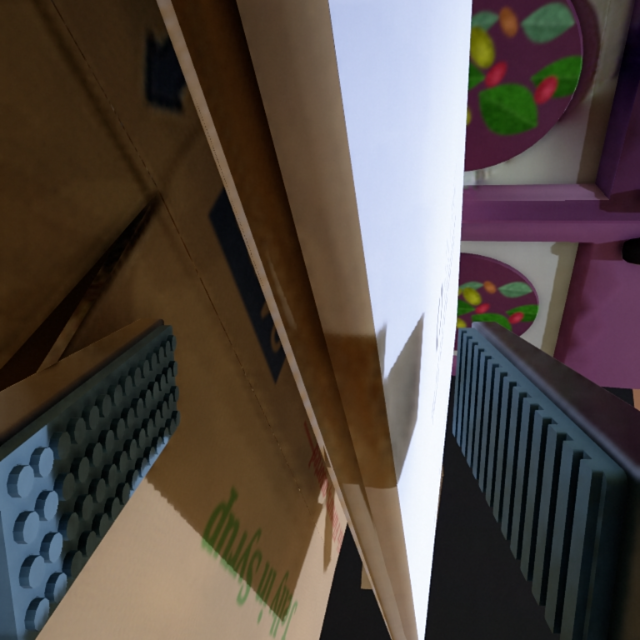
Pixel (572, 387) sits 7.3 centimeters from the camera.
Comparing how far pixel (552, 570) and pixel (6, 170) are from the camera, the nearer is pixel (552, 570).
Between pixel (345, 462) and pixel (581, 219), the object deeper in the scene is pixel (581, 219).
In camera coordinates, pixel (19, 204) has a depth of 10.1 centimeters.
